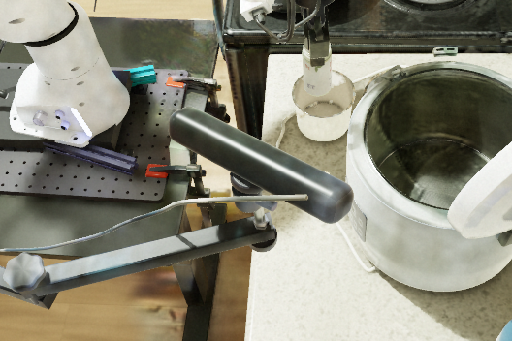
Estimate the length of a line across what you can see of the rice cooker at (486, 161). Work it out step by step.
Actual size ≈ 30.2 cm
Opposite edges: (484, 281), (489, 68)
Apparent size = √((489 - 484)² + (281 - 68)²) = 213 px
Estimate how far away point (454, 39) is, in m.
1.212
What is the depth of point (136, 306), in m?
1.996
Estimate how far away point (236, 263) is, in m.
2.045
